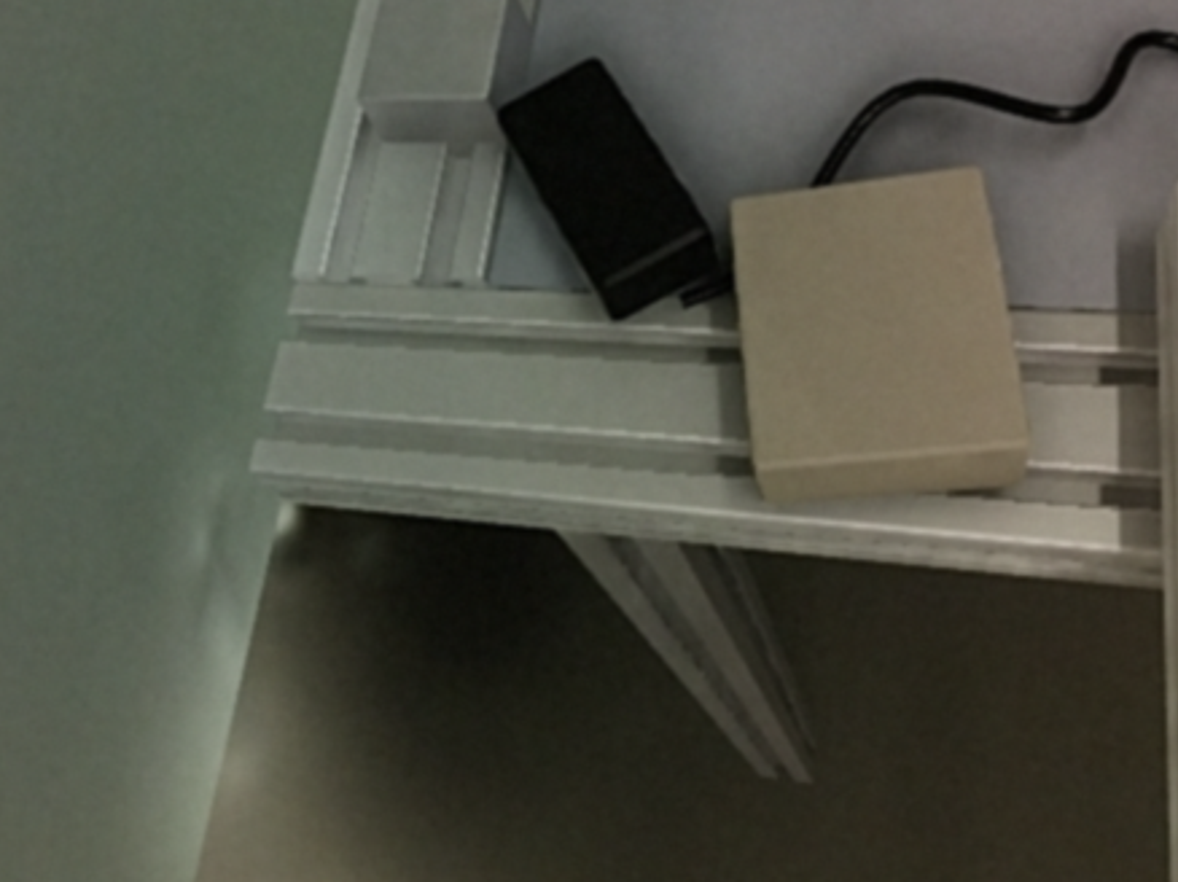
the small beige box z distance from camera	30.0 centimeters
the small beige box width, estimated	6.0 centimeters
